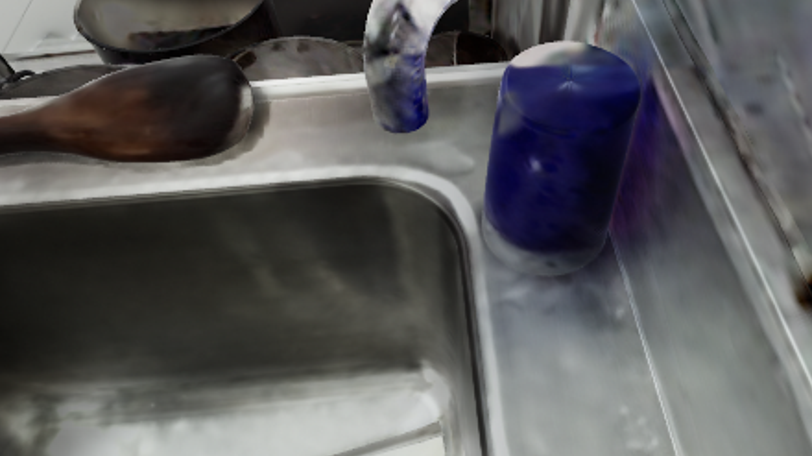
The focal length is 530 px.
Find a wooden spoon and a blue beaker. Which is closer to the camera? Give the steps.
Wooden spoon: pixel (124, 126), depth ≈ 35.9 cm
Blue beaker: pixel (573, 95), depth ≈ 24.1 cm
Comparison: 24.1 < 35.9
Closer: blue beaker
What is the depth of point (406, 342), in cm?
55.7
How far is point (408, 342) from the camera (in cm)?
55.6
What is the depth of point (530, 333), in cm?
29.8
